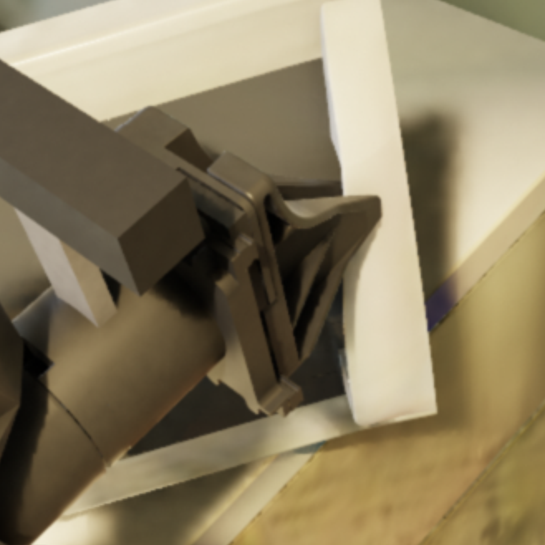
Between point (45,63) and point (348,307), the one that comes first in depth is point (45,63).
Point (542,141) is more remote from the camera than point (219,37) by 13.5 in.
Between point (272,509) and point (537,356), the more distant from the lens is point (537,356).
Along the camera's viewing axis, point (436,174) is 30.7 in out.
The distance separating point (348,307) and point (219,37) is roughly 5.4 in.
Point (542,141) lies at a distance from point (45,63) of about 17.0 in.
